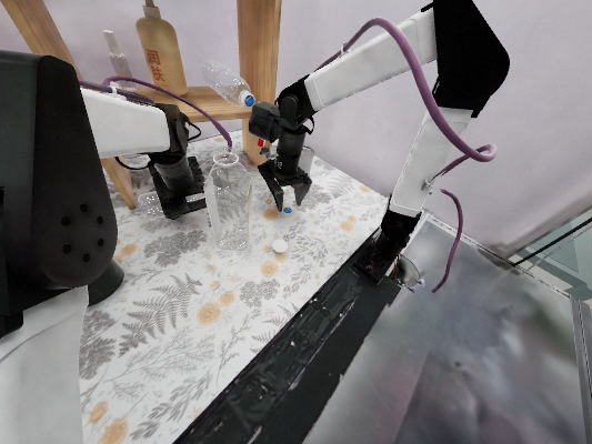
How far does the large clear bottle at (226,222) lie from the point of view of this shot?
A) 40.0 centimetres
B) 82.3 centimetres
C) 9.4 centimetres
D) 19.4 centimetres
A)

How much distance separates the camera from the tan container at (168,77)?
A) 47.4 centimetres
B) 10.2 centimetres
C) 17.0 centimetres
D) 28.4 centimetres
A)

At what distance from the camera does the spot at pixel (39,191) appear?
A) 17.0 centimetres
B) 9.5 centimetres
B)

